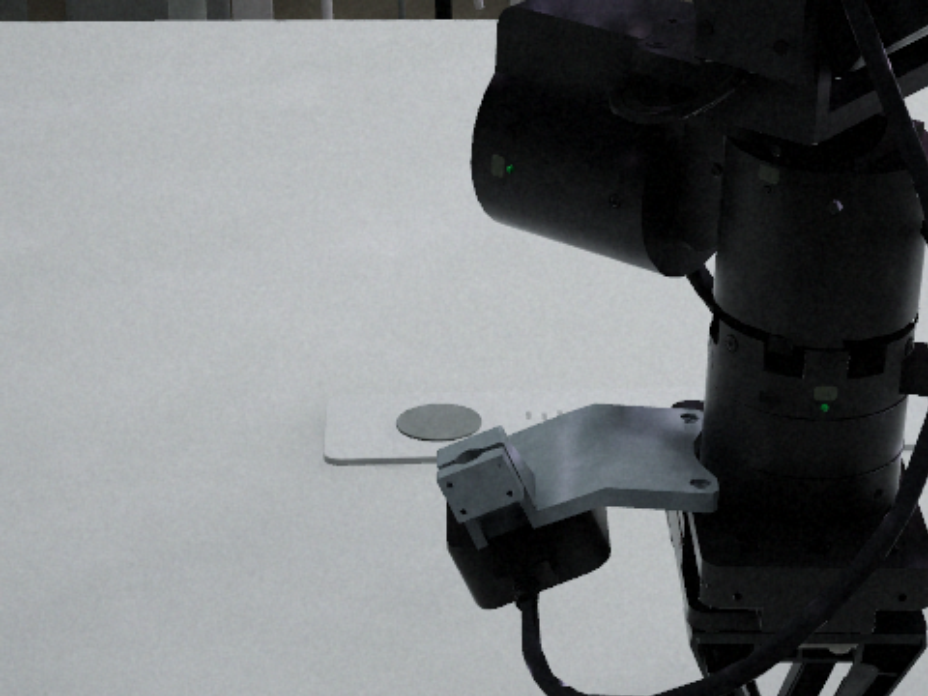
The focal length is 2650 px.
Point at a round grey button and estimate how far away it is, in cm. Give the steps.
Pixel: (435, 416)
Opposite edges: (396, 423), (481, 423)
Size in pixels = 481 - 396 = 85 px
Real size: about 3.3 cm
Distance = focal length * real size / size in pixels = 2650 * 3.3 / 85 = 102.9 cm
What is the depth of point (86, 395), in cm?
107.8
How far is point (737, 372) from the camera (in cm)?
72.0
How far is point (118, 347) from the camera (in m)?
1.12
